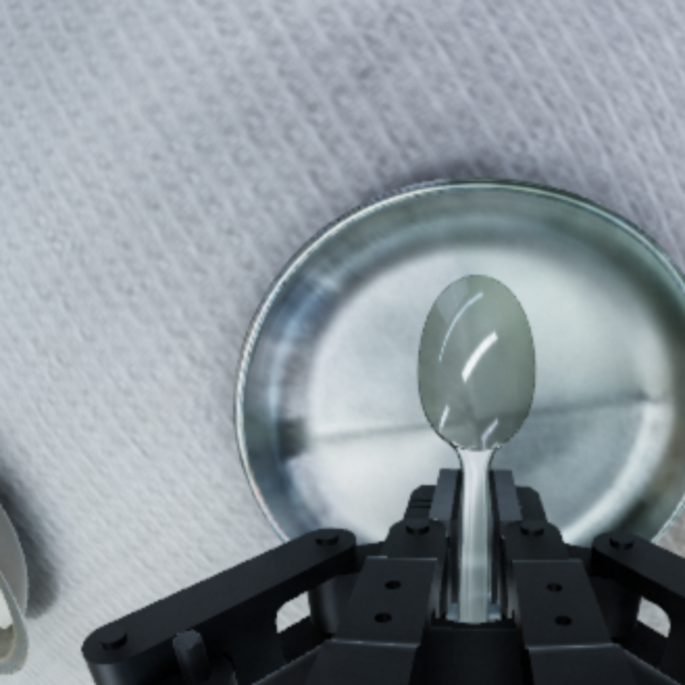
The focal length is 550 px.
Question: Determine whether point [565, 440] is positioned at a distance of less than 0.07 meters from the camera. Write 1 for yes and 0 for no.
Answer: 0

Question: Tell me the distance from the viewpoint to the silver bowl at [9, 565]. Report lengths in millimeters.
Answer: The camera is 200 millimeters from the silver bowl at [9, 565].

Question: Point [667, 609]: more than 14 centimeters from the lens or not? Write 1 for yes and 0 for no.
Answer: 0

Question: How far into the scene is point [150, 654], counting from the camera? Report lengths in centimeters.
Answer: 7.3 centimeters from the camera.

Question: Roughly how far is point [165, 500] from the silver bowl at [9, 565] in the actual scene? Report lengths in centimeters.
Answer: Straight line: 8.6 centimeters.

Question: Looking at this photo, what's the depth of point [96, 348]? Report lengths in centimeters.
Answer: Close to 18.7 centimeters.

